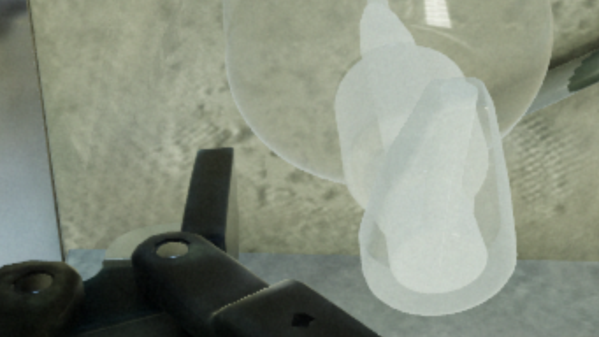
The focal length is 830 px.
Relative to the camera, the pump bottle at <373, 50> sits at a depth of 16.4 cm.
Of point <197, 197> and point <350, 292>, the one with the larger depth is point <350, 292>.
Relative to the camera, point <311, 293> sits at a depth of 9.9 cm.
